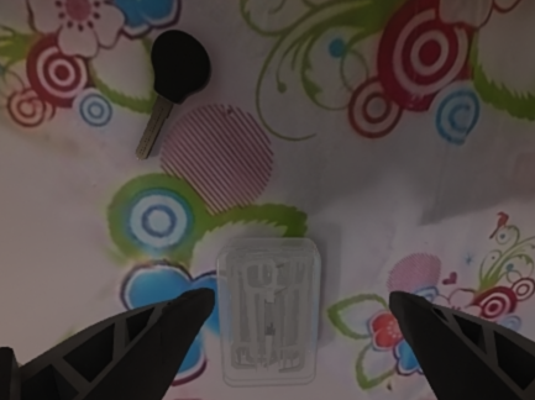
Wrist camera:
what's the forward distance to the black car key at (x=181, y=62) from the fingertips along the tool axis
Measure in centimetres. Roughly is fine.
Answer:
4 cm
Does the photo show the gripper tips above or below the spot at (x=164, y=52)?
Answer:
below
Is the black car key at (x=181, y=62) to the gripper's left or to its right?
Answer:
left
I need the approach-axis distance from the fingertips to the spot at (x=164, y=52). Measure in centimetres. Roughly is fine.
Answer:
4 cm
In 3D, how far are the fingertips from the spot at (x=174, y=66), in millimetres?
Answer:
129 mm
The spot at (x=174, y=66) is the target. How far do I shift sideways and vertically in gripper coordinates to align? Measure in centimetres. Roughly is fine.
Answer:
6 cm to the left, 11 cm up
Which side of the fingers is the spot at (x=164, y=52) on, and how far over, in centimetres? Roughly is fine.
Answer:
6 cm to the left
